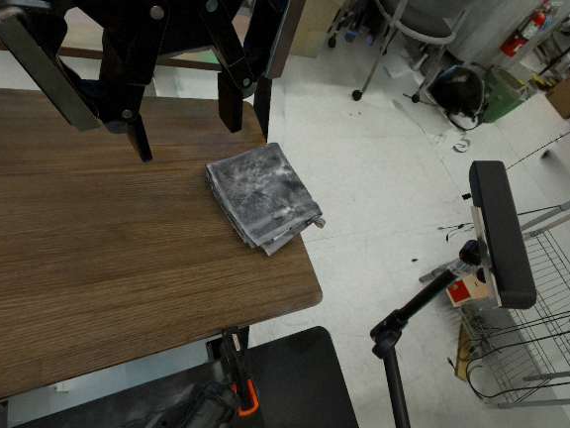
i need the depth for the grey towel at [269, 200]
1. 130 millimetres
2. 281 millimetres
3. 607 millimetres
4. 1310 millimetres
Answer: 3.
what is distance of point [340, 399] to the camera
1. 277 millimetres
2. 509 millimetres
Answer: 2.
If I'm looking through this camera, how far away is point [403, 374]?
1. 2647 millimetres
2. 10311 millimetres
3. 1341 millimetres
4. 5224 millimetres
Answer: 3.
